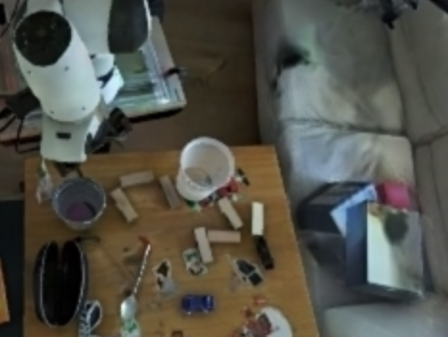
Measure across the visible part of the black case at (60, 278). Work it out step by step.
Real size ≈ 10.5 cm
Edge pixels: (32, 273), (88, 284)
Apparent size = √((88 − 32)² + (284 − 273)²) = 57 px
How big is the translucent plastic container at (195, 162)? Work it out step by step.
Real size ≈ 12.8 cm
Edge pixels: (205, 136), (205, 196)
Apparent size = 196 − 136 = 60 px
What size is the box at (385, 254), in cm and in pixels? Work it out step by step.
Real size ≈ 33.1 cm
Edge pixels: (385, 204), (385, 296)
Apparent size = 296 − 204 = 92 px
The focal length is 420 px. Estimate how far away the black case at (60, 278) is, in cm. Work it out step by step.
Distance from the camera = focal length × real size / apparent size = 420 × 10.5 / 57 = 77.4 cm
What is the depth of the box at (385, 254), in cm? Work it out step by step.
Distance from the camera = focal length × real size / apparent size = 420 × 33.1 / 92 = 151.1 cm
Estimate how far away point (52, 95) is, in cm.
53.6
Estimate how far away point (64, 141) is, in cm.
60.2
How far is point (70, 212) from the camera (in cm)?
87.8
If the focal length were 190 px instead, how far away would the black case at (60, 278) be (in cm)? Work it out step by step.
Distance from the camera = focal length × real size / apparent size = 190 × 10.5 / 57 = 35.0 cm
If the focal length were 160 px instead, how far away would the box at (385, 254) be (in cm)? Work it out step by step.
Distance from the camera = focal length × real size / apparent size = 160 × 33.1 / 92 = 57.6 cm
